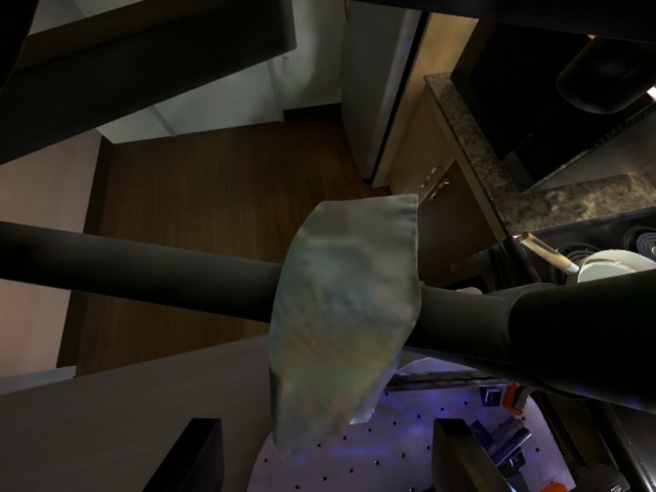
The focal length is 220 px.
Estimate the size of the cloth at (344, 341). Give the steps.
Physical size: about 7.3 cm
Edge pixels: (344, 200), (344, 431)
Size in the image = 431 - 200 = 231 px
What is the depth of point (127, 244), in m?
0.078
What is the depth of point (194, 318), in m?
1.411
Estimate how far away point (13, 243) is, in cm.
7.8
